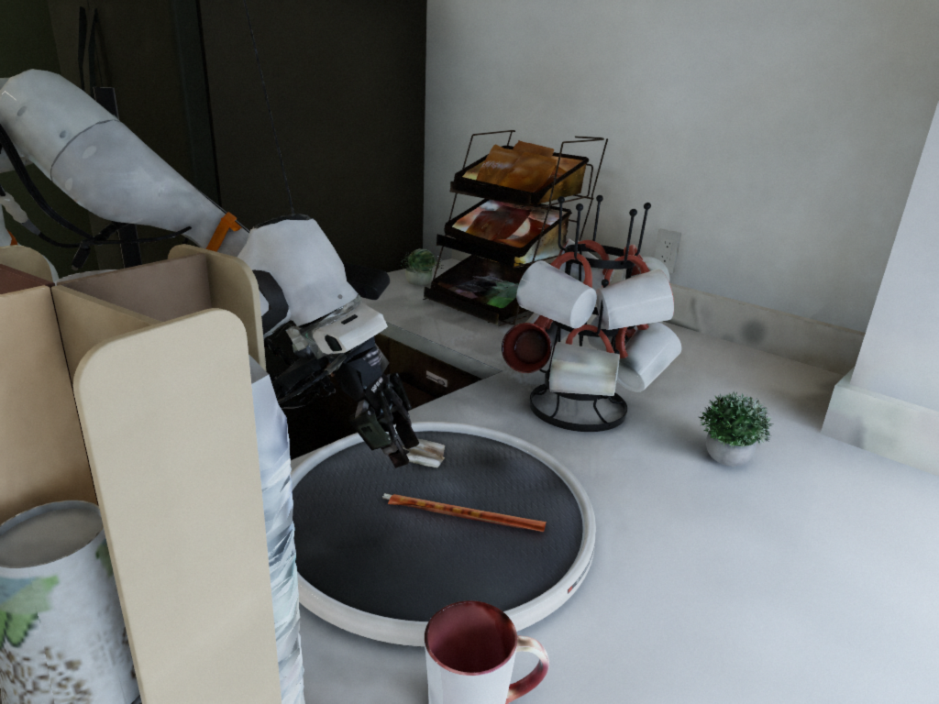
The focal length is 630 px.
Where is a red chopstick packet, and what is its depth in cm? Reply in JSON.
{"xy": [392, 498], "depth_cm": 90.6}
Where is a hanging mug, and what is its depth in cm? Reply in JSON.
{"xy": [569, 307], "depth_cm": 102.7}
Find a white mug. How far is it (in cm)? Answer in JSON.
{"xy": [474, 674], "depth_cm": 55.3}
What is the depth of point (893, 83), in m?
1.281
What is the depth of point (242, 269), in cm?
43.8
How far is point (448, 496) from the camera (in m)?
0.928
